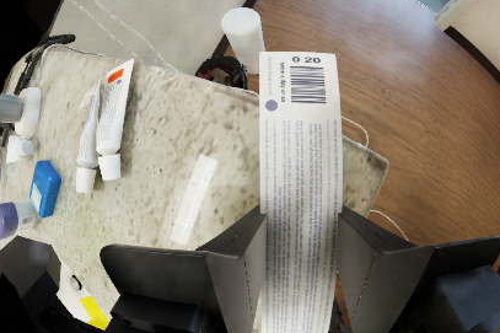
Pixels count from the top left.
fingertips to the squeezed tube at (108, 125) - 5.9 inches
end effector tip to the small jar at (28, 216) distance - 11.4 inches
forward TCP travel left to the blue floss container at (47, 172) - 1.3 inches
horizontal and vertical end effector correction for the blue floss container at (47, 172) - 9.3 inches left; 0.4 inches up
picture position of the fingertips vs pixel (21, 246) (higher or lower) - higher
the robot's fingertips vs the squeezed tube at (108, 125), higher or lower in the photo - lower
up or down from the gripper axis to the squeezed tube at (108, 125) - up
